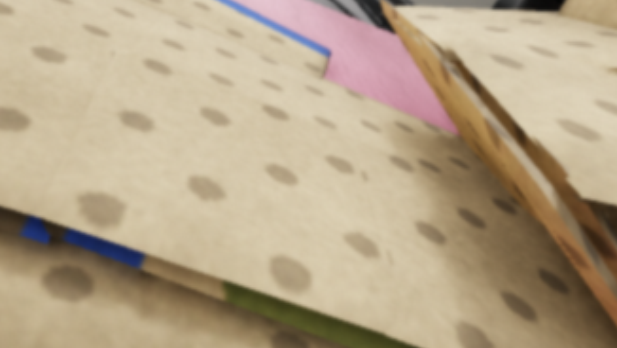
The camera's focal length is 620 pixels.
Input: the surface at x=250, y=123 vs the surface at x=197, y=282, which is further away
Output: The surface at x=250, y=123.
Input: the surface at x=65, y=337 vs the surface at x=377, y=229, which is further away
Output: The surface at x=377, y=229.
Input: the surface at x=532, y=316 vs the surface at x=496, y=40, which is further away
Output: The surface at x=496, y=40.
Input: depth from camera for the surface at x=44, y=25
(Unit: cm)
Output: 15.8 centimeters.
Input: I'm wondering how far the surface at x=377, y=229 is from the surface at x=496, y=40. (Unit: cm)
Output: 6.5 centimeters.
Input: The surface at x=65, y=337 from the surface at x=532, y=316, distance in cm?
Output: 10.1 centimeters.
